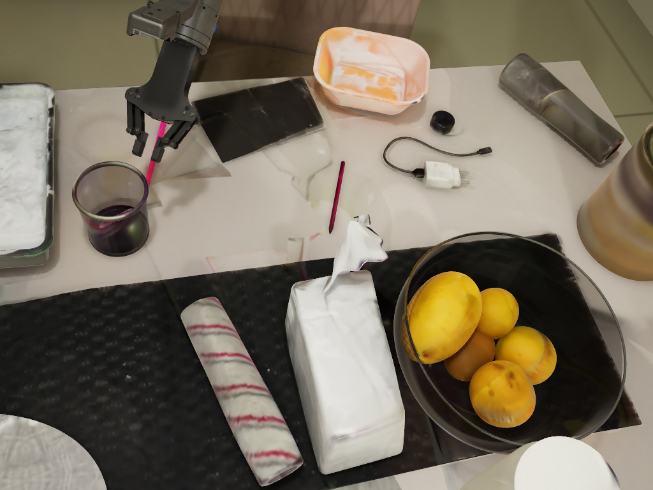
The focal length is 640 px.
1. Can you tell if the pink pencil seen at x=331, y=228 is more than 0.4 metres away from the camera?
yes
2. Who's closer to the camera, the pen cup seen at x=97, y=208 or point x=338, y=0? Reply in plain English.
The pen cup seen at x=97, y=208, it seems.
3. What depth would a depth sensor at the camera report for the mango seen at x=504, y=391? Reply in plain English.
The depth is 0.762 metres.
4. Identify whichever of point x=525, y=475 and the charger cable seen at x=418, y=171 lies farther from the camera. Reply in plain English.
I'd go with the charger cable seen at x=418, y=171.
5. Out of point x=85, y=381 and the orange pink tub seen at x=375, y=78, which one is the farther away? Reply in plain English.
The orange pink tub seen at x=375, y=78, by depth.
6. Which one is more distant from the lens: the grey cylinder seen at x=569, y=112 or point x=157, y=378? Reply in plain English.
That would be the grey cylinder seen at x=569, y=112.
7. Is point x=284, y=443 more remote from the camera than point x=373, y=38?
no
